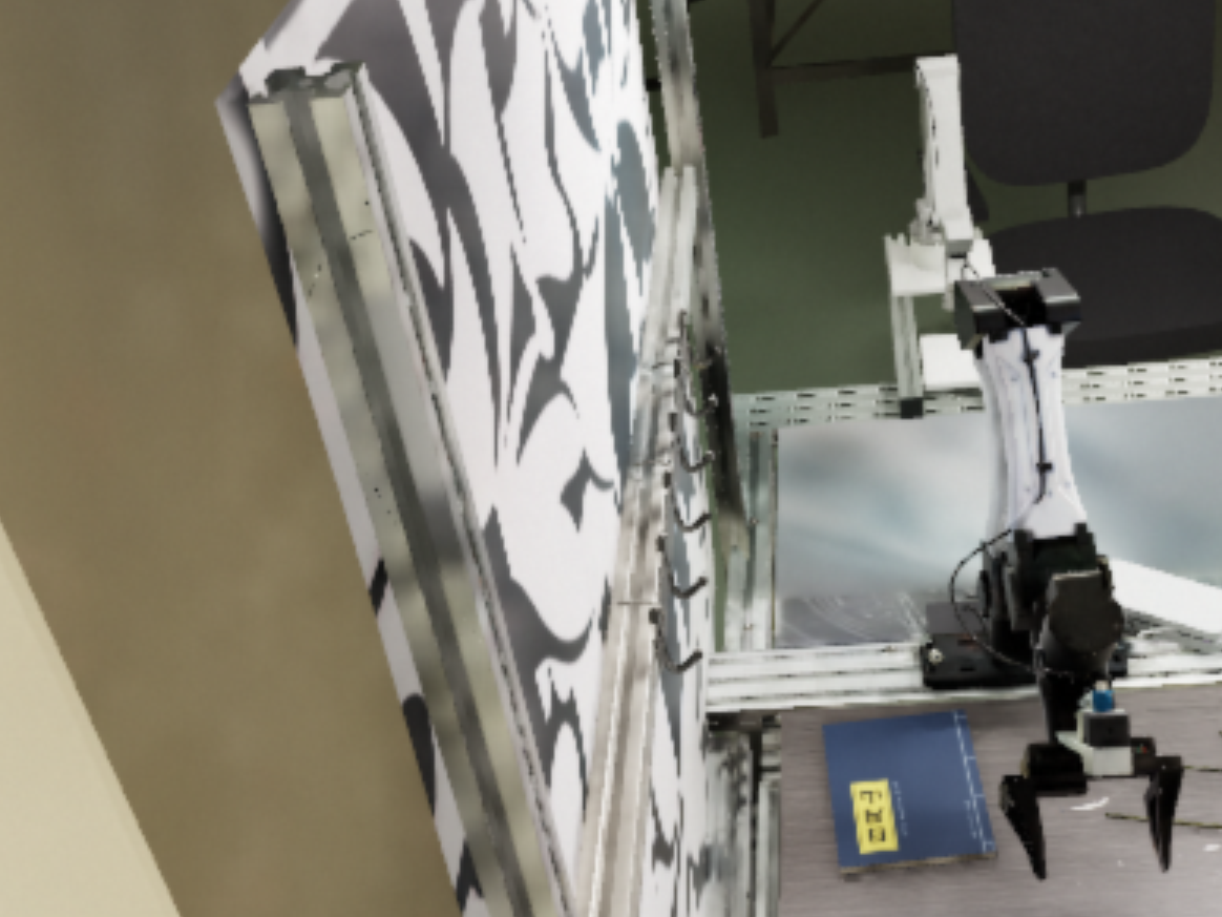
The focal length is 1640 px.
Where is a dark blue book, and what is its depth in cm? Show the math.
Location: (905, 814)
Edge pixels: (831, 800), (982, 783)
Apparent size = √((982 - 831)² + (800 - 783)²) = 152 px
True size ≈ 13.9 cm
Distance = focal length × true size / apparent size = 1640 × 13.9 / 152 = 150.0 cm
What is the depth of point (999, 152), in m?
2.957
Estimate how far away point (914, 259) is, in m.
2.250
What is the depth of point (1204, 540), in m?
1.775
